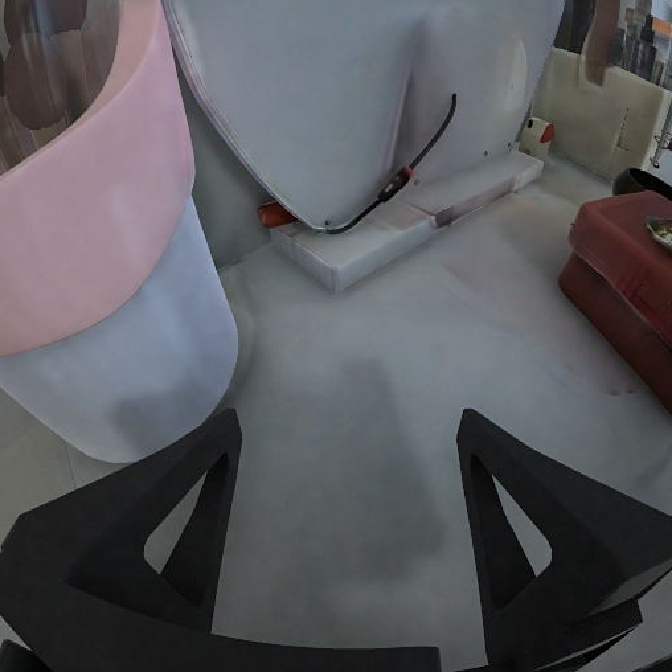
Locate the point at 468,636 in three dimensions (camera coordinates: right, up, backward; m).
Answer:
(0.051, -0.119, -0.096)

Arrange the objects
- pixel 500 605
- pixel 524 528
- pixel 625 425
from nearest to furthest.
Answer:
pixel 500 605, pixel 524 528, pixel 625 425

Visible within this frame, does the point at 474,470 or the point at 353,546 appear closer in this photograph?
the point at 474,470

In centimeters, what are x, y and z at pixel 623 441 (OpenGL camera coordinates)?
(15.3, -5.9, -13.8)

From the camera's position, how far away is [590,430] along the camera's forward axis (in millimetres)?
146

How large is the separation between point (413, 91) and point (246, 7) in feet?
0.420

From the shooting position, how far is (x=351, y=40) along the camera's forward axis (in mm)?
141

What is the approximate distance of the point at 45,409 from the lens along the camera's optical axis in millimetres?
96

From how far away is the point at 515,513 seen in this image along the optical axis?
127 mm

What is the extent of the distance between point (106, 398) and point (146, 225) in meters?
0.062

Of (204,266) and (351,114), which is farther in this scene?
(351,114)

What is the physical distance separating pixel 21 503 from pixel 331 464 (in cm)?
33.6

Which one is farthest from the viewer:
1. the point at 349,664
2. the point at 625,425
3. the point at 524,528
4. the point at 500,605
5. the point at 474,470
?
the point at 625,425

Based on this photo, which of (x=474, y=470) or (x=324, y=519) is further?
(x=324, y=519)

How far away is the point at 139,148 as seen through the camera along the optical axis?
0.074 metres

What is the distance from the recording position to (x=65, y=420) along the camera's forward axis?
103 mm

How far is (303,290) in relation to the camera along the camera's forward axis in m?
0.220

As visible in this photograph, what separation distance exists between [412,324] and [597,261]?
12.3 centimetres

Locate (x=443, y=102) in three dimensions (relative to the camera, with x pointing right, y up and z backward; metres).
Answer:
(0.079, 0.172, -0.212)

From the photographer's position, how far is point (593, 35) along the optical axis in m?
0.220

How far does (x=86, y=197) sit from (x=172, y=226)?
3.4 cm

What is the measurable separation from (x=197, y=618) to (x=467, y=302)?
20.6cm

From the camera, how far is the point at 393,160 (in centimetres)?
22.1
